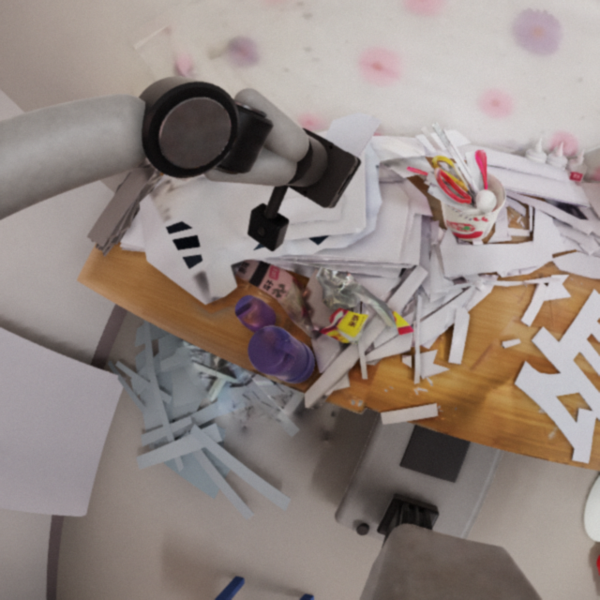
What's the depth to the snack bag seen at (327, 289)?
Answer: 483 millimetres
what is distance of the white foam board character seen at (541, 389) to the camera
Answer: 345 millimetres
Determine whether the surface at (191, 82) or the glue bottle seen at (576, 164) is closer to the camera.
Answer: The surface at (191, 82)
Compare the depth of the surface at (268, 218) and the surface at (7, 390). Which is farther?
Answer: The surface at (7, 390)
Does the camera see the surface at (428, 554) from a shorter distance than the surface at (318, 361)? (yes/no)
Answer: Yes
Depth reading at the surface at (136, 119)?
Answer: 128 millimetres
